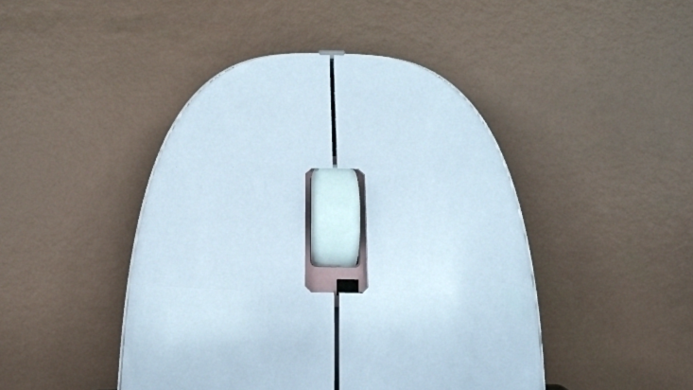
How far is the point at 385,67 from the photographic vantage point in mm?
95

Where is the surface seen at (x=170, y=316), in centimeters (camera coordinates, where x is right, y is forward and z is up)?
(-2.4, 8.2, -1.7)

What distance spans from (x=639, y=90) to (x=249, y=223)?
9.1 centimetres

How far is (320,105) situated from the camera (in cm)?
9.1

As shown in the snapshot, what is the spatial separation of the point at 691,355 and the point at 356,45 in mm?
90

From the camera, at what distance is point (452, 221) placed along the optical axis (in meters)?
0.088

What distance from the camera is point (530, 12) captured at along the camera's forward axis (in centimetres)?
12.7

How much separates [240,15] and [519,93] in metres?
0.060

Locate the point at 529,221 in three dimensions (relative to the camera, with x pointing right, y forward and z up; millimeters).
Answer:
(36, 125, -5)

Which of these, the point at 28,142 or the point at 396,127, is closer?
the point at 396,127

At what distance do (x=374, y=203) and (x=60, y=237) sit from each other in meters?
0.067

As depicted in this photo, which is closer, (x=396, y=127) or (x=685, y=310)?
(x=396, y=127)

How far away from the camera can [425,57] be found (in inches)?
4.88

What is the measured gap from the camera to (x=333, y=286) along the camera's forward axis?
0.084 m

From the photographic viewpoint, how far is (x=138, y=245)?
86mm

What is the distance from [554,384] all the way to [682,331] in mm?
48

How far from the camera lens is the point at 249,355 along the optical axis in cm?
8.0

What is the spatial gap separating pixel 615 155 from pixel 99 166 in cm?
10.4

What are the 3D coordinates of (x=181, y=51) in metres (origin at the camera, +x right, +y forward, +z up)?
(-0.034, 0.118, 0.029)

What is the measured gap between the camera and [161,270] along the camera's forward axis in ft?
0.274
